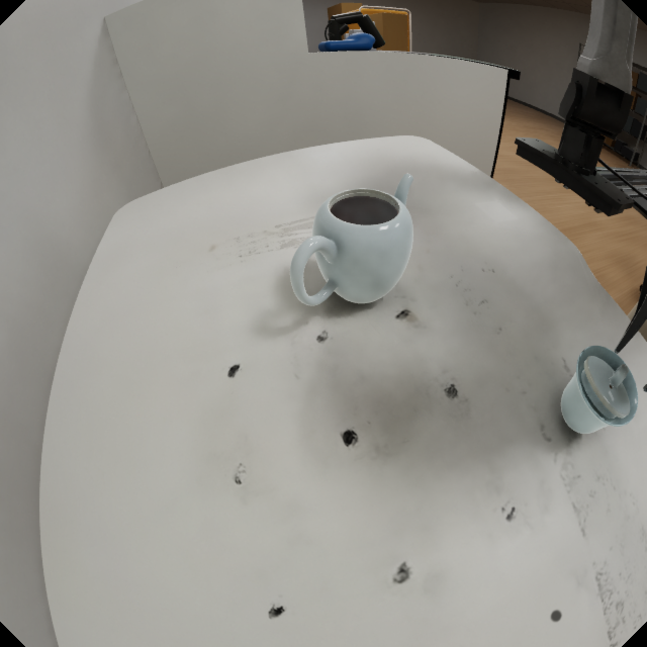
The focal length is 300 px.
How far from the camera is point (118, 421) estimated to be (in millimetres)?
185

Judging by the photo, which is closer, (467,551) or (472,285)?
(467,551)

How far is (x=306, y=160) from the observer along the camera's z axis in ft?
1.424

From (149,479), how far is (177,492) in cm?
2.4

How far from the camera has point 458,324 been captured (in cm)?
21.5

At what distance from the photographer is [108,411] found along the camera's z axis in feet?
0.622

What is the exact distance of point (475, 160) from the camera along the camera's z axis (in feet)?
3.489

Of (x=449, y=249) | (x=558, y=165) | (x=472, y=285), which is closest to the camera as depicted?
(x=472, y=285)

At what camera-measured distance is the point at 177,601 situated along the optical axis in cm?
10.8

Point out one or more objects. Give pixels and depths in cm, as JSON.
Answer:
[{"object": "pale blue porcelain teapot", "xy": [376, 236], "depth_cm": 17.1}, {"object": "pale blue teaware", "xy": [611, 387], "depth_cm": 11.5}]

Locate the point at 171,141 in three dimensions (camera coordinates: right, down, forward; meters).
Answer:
(-0.450, -0.540, 0.705)

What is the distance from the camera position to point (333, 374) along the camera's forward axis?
19.9cm

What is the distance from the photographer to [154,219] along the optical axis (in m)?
0.370

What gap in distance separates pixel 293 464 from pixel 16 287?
34.5 cm

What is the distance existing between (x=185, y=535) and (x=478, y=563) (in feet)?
0.552

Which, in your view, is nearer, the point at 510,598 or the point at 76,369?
the point at 510,598

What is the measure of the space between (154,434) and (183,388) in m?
0.040

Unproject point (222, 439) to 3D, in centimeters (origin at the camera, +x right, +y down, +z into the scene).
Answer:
(-6.4, 7.3, 17.5)
